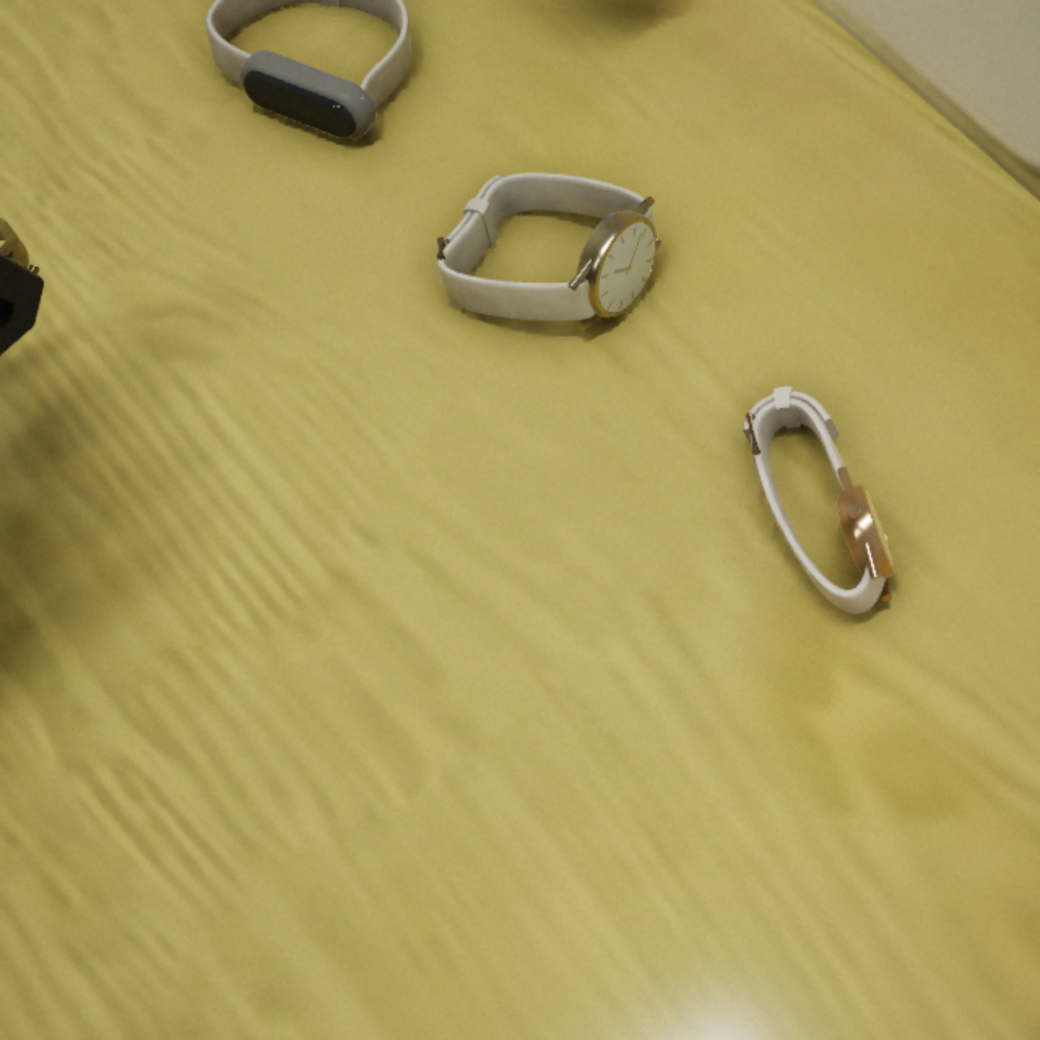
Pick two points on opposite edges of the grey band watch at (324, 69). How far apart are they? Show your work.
True size ≈ 6.4 cm
Endpoints: (219, 69), (407, 69)
Apparent size = 407 − 219 = 188 px
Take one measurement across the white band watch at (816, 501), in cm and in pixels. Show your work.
True size ≈ 2.4 cm
Endpoints: (776, 522), (853, 484)
Apparent size = √((853 − 776)² + (522 − 484)²) = 86 px
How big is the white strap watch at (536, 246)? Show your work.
True size ≈ 6.3 cm
Endpoints: (452, 233), (653, 264)
Apparent size = √((653 − 452)² + (264 − 233)²) = 203 px
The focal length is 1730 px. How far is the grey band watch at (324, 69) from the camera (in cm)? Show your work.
Distance = focal length × true size ÷ apparent size = 1730 × 6.4 ÷ 188 = 58.9 cm
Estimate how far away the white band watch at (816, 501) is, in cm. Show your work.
Distance = focal length × true size ÷ apparent size = 1730 × 2.4 ÷ 86 = 48.3 cm
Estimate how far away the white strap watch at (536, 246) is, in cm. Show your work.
Distance = focal length × true size ÷ apparent size = 1730 × 6.3 ÷ 203 = 53.7 cm
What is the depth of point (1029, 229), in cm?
54.9
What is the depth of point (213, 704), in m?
0.473
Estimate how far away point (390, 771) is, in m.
0.461
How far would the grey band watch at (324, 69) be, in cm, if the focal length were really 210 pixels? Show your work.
Distance = focal length × true size ÷ apparent size = 210 × 6.4 ÷ 188 = 7.1 cm
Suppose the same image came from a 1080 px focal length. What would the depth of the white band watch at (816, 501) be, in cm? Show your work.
Distance = focal length × true size ÷ apparent size = 1080 × 2.4 ÷ 86 = 30.1 cm
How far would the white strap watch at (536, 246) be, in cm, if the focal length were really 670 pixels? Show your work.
Distance = focal length × true size ÷ apparent size = 670 × 6.3 ÷ 203 = 20.8 cm
